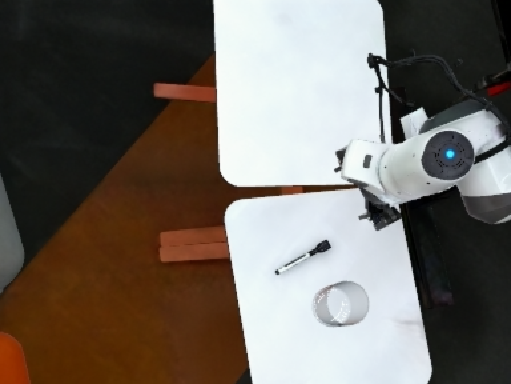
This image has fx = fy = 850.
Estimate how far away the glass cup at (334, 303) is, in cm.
154.8
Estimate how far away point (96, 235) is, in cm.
222.9
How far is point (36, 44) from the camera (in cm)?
228.9
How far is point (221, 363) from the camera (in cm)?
222.5
